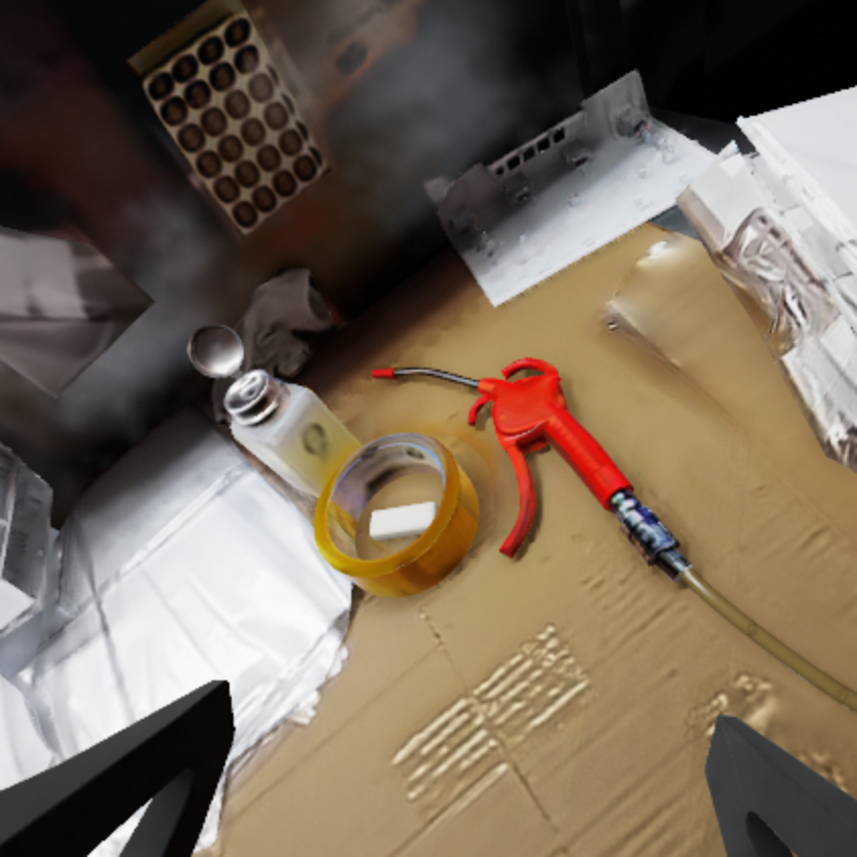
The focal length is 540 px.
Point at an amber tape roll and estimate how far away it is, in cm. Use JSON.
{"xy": [336, 520], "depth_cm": 37.4}
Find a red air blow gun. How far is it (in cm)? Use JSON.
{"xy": [547, 413], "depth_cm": 35.5}
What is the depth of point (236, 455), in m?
0.45
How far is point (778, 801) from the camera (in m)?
0.08
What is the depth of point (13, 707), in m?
0.35
